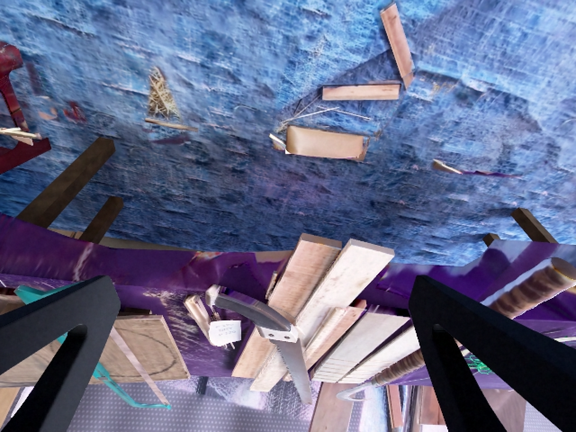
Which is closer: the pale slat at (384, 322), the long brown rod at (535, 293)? the long brown rod
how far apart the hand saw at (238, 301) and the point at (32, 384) 491 millimetres
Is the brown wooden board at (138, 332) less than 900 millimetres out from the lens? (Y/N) Y
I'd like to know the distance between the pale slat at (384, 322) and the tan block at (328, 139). 534 millimetres
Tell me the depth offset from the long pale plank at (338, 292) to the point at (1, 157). 341 millimetres
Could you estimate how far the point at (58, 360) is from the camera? 73 millimetres
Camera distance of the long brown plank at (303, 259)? 329 millimetres
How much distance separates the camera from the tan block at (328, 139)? 786 millimetres
